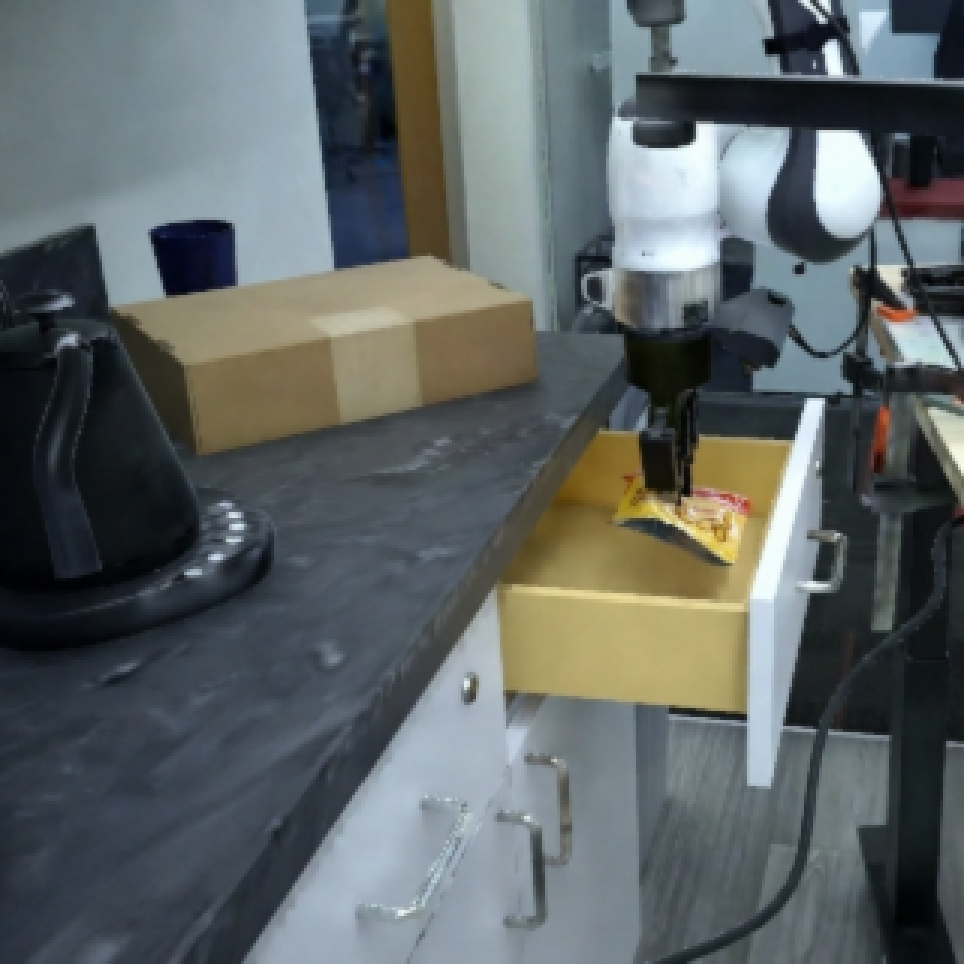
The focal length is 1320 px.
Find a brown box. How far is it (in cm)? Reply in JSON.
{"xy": [390, 356], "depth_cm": 114.2}
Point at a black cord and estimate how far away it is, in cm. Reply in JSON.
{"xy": [926, 613], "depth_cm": 94.3}
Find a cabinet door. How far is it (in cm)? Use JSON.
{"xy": [489, 884], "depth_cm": 100.8}
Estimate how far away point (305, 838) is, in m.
0.662
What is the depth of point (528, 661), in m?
1.049
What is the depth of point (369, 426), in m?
1.133
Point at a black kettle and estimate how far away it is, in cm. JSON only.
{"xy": [58, 513], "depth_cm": 70.6}
